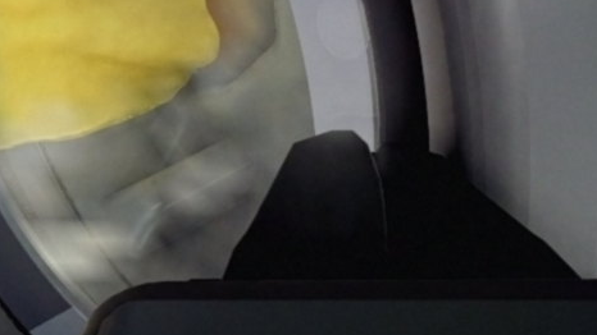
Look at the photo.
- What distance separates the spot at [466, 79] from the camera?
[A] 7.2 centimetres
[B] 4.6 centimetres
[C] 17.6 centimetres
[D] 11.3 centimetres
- [A]
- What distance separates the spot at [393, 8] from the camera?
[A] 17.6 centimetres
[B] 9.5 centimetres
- [B]
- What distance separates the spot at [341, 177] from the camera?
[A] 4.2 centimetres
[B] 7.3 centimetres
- [B]
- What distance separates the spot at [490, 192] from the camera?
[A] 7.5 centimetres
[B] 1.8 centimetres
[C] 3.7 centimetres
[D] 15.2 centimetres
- [A]
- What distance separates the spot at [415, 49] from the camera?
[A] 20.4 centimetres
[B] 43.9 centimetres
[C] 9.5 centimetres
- [C]
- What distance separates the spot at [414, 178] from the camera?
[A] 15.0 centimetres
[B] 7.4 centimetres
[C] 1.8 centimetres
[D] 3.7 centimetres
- [B]
